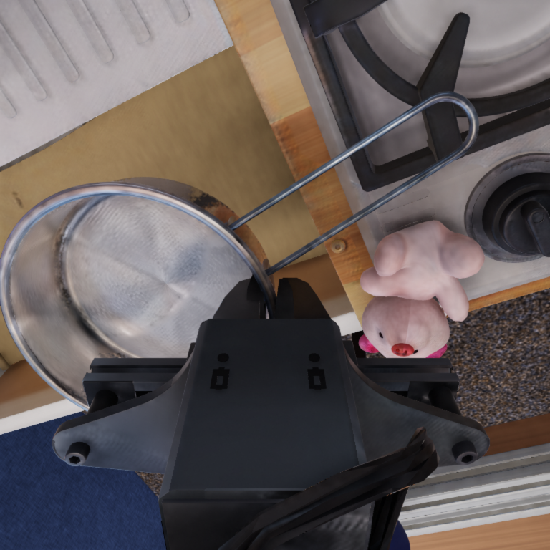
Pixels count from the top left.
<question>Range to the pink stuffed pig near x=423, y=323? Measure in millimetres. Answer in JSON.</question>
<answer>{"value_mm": 200}</answer>
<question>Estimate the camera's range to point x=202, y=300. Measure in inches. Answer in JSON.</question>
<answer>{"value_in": 7.3}</answer>
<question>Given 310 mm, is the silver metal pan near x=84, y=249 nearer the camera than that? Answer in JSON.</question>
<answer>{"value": true}</answer>
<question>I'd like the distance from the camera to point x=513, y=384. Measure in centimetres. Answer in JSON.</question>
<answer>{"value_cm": 94.3}</answer>
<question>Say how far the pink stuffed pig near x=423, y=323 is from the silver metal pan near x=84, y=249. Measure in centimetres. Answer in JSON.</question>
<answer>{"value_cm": 14.0}</answer>
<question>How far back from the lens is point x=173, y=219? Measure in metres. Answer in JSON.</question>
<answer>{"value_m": 0.171}</answer>
